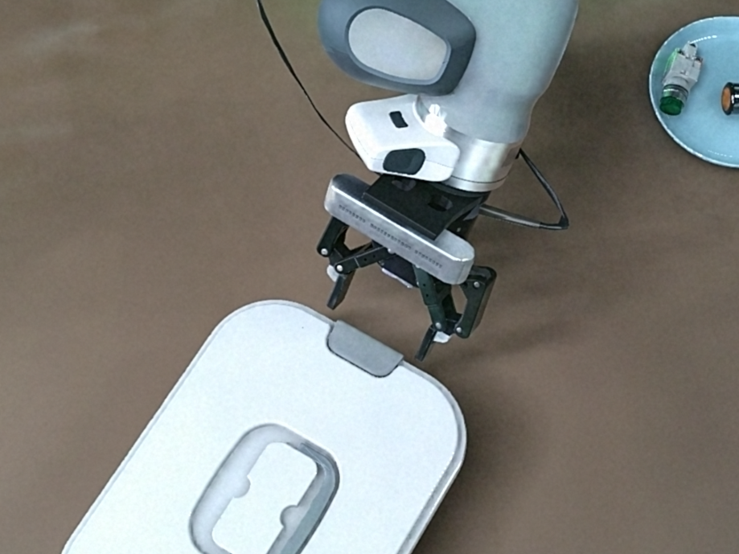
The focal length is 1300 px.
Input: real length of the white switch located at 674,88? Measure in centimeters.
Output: Roughly 8 centimetres.
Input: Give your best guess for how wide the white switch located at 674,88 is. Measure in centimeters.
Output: Roughly 4 centimetres.
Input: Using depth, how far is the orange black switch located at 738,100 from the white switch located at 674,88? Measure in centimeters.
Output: Roughly 7 centimetres.
